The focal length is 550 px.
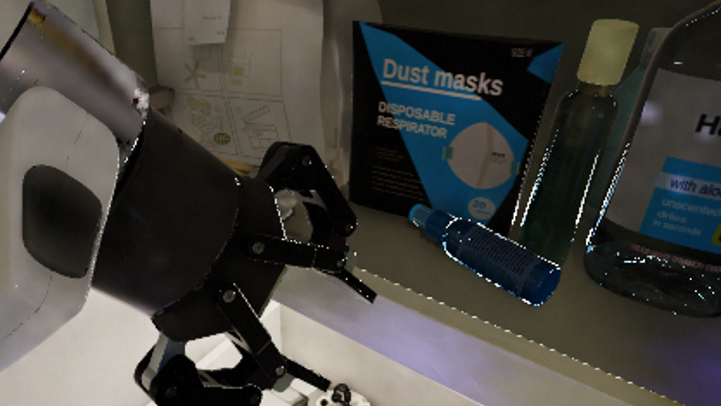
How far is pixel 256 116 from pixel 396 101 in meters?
0.137

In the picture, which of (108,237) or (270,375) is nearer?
(108,237)

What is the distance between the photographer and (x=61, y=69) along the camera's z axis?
0.159 metres

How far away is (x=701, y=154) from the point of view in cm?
34.5

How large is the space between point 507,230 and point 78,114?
371 millimetres

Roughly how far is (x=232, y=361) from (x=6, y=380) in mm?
382

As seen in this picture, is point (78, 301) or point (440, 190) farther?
point (440, 190)

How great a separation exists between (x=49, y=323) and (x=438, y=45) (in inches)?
12.93

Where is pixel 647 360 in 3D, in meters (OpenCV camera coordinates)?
(0.177, 0.099, 0.361)

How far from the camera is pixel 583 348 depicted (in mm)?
366

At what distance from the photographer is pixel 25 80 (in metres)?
0.150

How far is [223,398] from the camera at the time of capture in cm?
25.1

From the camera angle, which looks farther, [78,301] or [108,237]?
[108,237]

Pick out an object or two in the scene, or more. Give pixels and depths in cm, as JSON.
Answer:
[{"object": "blue spray bottle", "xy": [504, 258], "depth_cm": 39.6}, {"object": "green bottle", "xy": [564, 180], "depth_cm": 39.5}]

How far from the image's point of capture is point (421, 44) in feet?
1.312

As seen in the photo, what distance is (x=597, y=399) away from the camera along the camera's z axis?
33.8 cm

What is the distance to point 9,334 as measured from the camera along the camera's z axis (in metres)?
0.128

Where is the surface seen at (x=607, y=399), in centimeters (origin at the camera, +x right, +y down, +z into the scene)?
(14.2, 11.5, 33.4)
